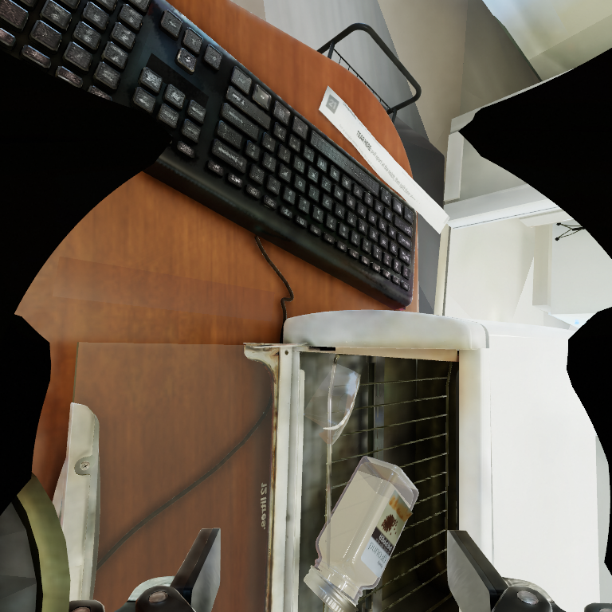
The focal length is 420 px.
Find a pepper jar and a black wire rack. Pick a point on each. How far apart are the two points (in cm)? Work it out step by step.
Pepper jar: at (373, 494), depth: about 33.0 cm
Black wire rack: at (399, 66), depth: about 115.1 cm
Offset in the image plane: about 83.9 cm
Depth offset = 115.1 - 33.0 = 82.1 cm
Distance = sqrt(offset in the image plane^2 + depth offset^2) = sqrt(83.9^2 + 82.1^2) = 117.4 cm
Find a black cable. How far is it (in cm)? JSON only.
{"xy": [259, 242], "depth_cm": 37.9}
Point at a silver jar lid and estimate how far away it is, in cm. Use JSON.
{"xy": [338, 601], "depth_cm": 29.2}
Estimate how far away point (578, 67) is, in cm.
1.4
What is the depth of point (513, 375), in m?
0.269
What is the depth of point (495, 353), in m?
0.254
